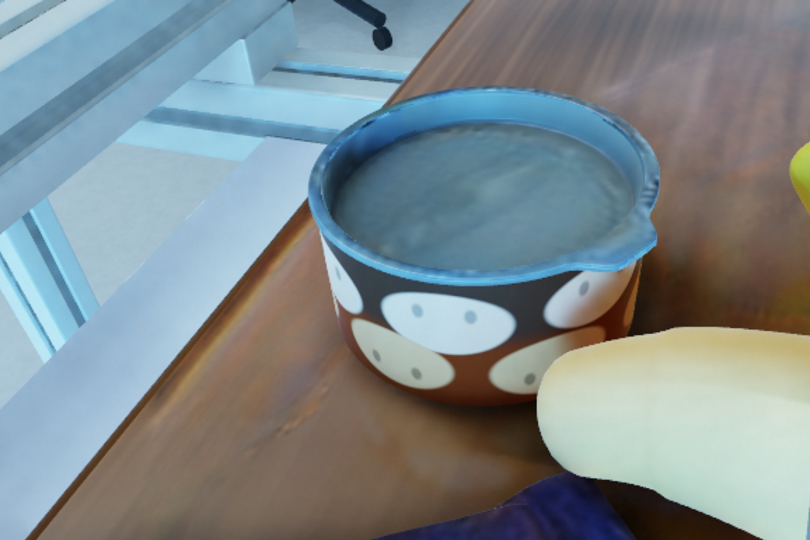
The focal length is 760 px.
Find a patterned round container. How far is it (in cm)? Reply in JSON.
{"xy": [484, 240], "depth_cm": 14.0}
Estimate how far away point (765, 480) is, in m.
0.093
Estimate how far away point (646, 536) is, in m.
0.122
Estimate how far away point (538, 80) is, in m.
0.238
